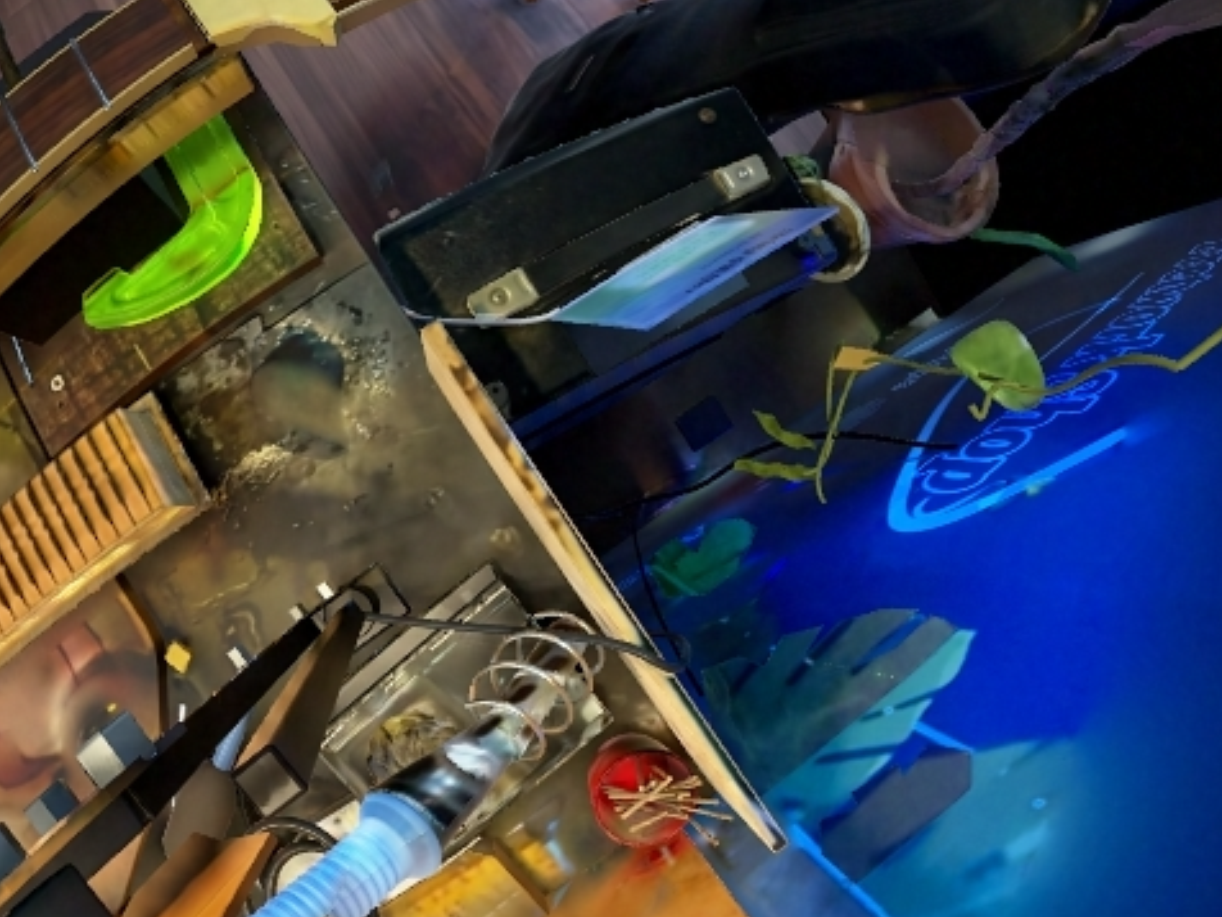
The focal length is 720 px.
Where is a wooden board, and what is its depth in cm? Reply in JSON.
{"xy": [609, 602], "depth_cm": 26.8}
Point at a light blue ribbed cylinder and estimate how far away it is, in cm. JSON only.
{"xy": [381, 854], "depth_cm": 19.2}
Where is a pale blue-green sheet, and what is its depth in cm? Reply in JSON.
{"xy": [658, 276], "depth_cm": 42.6}
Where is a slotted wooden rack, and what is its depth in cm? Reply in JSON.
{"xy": [86, 512], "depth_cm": 23.7}
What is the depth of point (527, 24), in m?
1.112
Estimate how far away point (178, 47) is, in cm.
17.1
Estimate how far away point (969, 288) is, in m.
1.406
